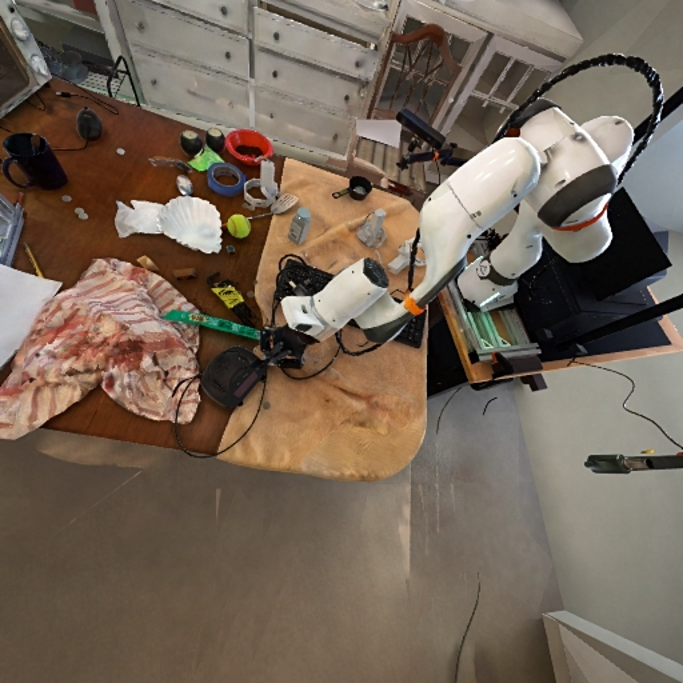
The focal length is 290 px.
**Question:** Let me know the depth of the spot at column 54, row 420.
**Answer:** approximately 593 mm

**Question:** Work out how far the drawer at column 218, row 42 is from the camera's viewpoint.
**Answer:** approximately 1596 mm

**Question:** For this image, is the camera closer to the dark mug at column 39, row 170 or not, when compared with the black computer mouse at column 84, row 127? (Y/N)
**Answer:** Y

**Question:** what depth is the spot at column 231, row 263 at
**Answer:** approximately 834 mm

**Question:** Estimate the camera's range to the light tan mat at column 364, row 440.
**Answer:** approximately 737 mm

